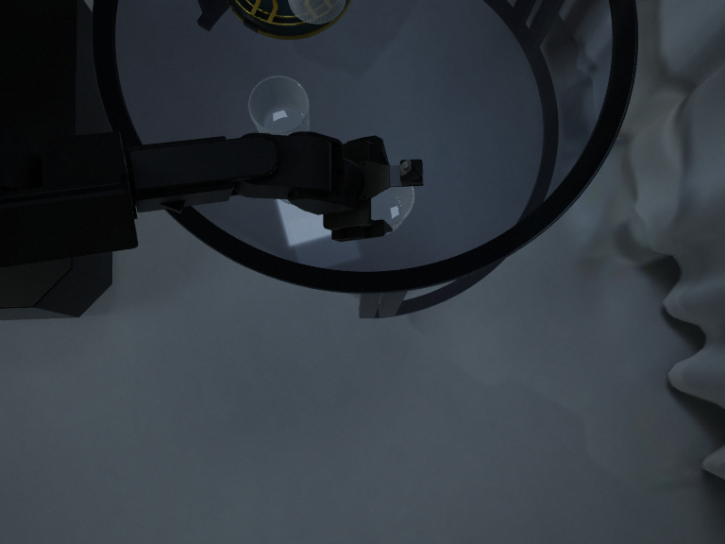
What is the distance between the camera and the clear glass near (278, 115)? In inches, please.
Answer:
42.4 inches
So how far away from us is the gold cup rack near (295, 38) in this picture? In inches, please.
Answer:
43.1 inches
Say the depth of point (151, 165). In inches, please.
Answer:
29.9 inches
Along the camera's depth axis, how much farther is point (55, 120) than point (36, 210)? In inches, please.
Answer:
22.2 inches
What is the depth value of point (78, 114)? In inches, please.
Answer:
50.8 inches
